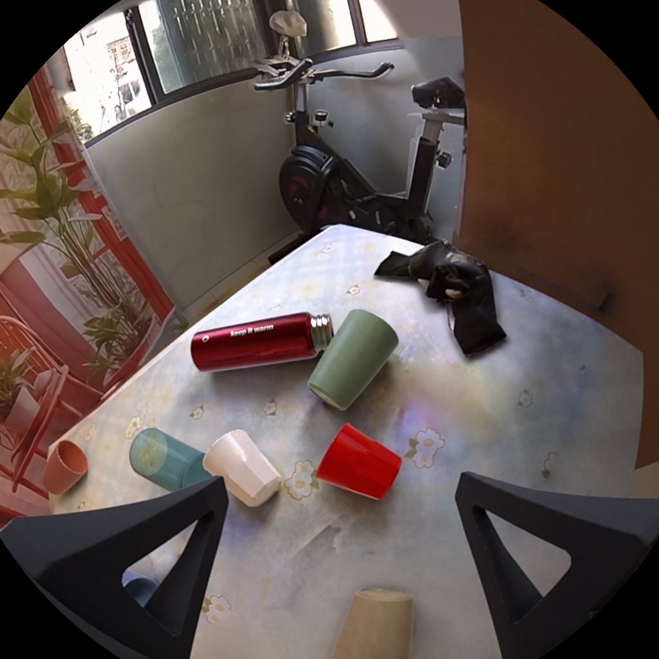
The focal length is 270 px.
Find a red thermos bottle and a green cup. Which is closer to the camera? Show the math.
Red thermos bottle: pixel (233, 345), depth ≈ 33.2 cm
Green cup: pixel (374, 342), depth ≈ 28.8 cm
Comparison: 28.8 < 33.2
Answer: green cup
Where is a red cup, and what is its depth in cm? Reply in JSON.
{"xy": [369, 457], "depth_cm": 21.6}
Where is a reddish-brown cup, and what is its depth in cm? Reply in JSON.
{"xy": [62, 457], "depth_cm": 27.7}
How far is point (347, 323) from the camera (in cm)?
30.7
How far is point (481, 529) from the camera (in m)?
0.063
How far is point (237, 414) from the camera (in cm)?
32.9
